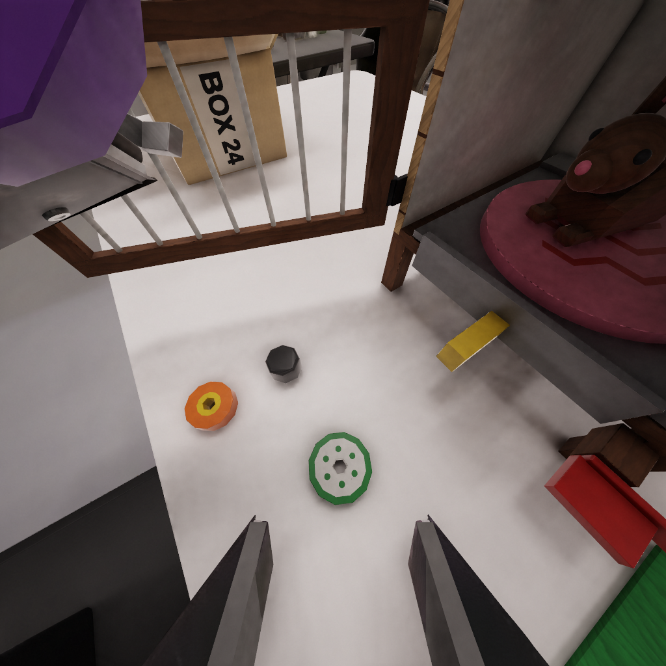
Not the length, the width: how wide is the black cylinder (mm)?
The black cylinder: about 22 mm.

teleop here, will the green white disc located at (334, 449) fit between the pads at 15 mm open? Yes or no?
no

